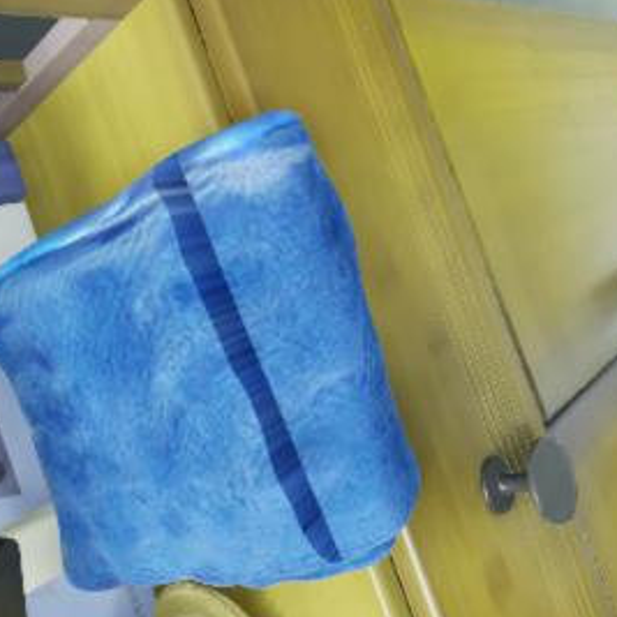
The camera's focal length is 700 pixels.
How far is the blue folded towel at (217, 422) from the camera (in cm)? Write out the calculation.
Real size ≈ 15.8 cm
Opposite edges: (114, 196), (290, 582)
Size in pixels = √((290 - 114)² + (582 - 196)²) = 424 px
Distance = focal length × real size / size in pixels = 700 × 15.8 / 424 = 26.1 cm
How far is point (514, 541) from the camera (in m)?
0.360
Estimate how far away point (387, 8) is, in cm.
42.2
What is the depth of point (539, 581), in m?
0.366
